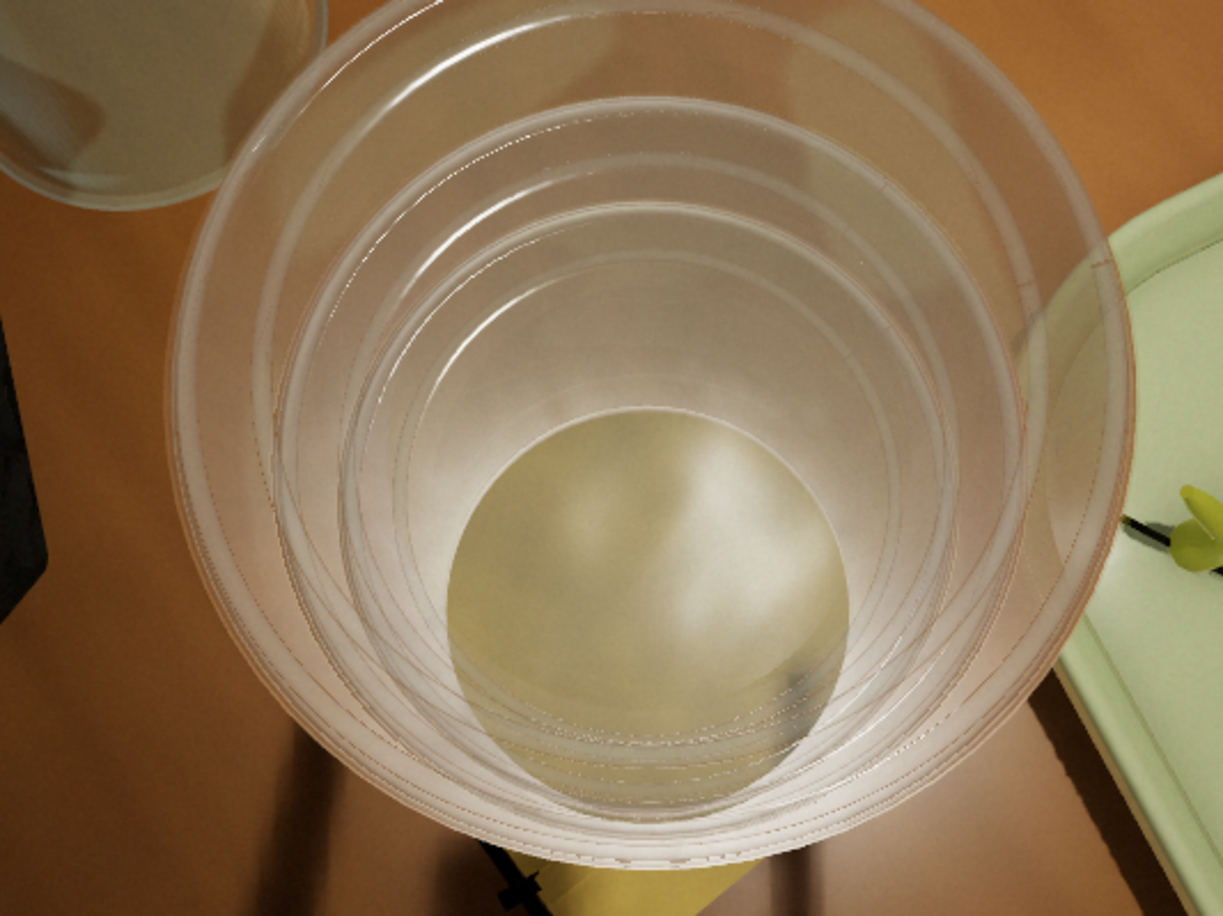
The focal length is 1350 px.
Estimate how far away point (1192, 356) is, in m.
0.287
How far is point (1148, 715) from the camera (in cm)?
27.4
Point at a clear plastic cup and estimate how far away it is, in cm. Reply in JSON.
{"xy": [602, 602], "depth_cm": 9.5}
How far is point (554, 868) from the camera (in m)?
0.270
